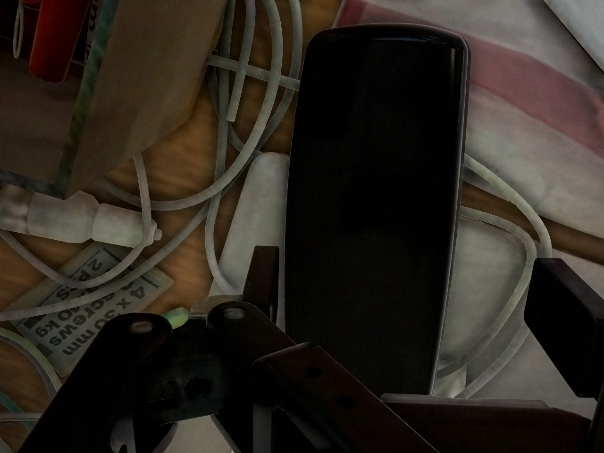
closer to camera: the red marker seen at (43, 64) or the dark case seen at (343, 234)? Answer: The red marker
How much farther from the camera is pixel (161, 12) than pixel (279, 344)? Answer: Approx. 2.4 cm
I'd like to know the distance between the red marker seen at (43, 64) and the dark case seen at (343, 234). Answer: Approx. 11.0 cm
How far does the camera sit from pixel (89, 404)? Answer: Approx. 8.8 cm
